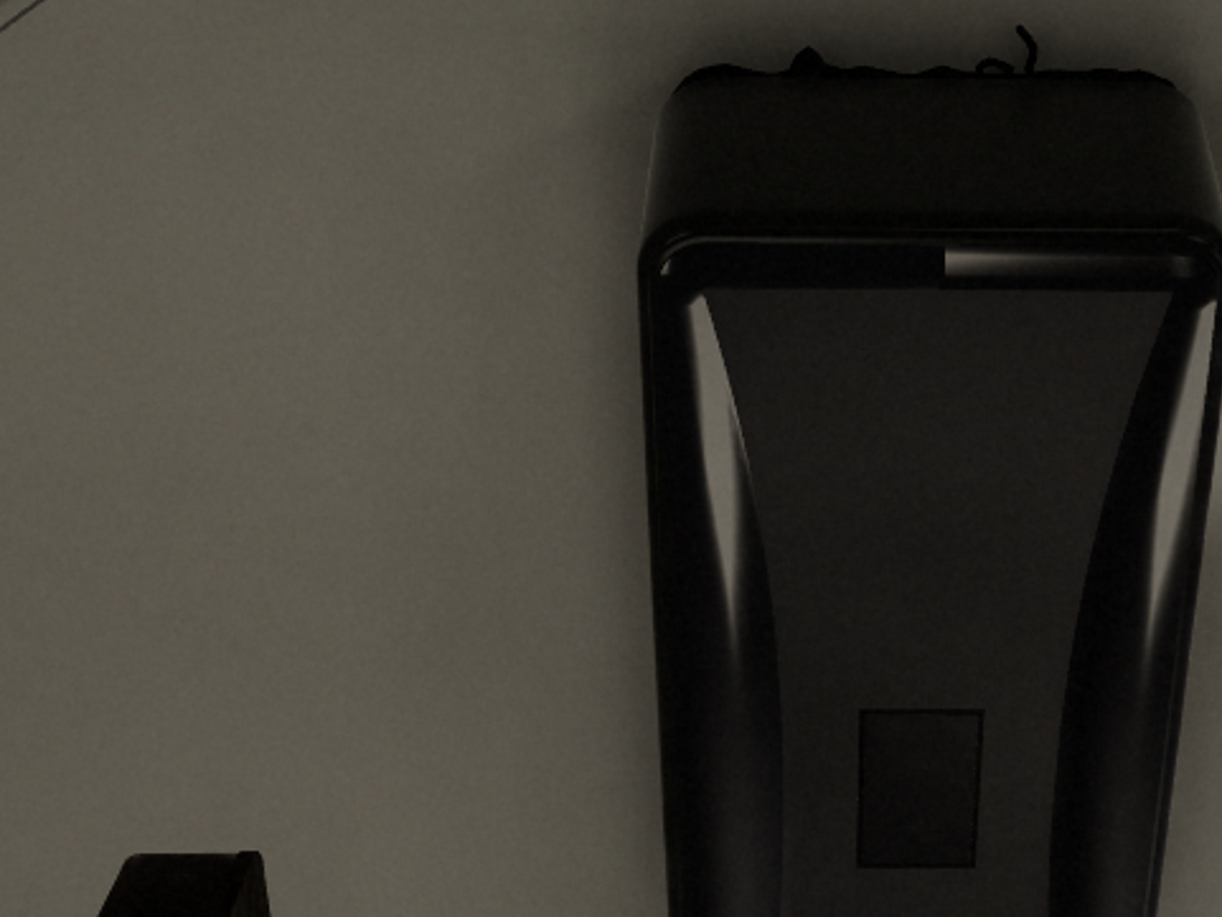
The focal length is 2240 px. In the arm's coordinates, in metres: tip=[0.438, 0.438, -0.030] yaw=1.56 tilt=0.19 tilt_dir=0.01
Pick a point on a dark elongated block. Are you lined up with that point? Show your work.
Dark elongated block: pixel (976, 293)
Where the gripper would land: (967, 402)
Error right in the image ≈ 0.000 m
Error up in the image ≈ 0.011 m
Image right, in the arm's axes = (cos(yaw), sin(yaw)) = (cos(1.56), sin(1.56)) = (0.011, 1.000)
Image up, in the arm's axes = (-sin(yaw), cos(yaw)) = (-1.000, 0.011)
Move = error right · image right + error up · image up = 0.000 · (0.011, 1.000) + 0.011 · (-1.000, 0.011) = (-0.011, 0.000) m
Goal = tip + move = (0.438, 0.438) + (-0.011, 0.000) = (0.427, 0.438) m
Distance to move = √((-0.011)² + 0.000²) = 0.011 m
Lined up (within 0.02 m)? 0.011 < 0.02, so yes
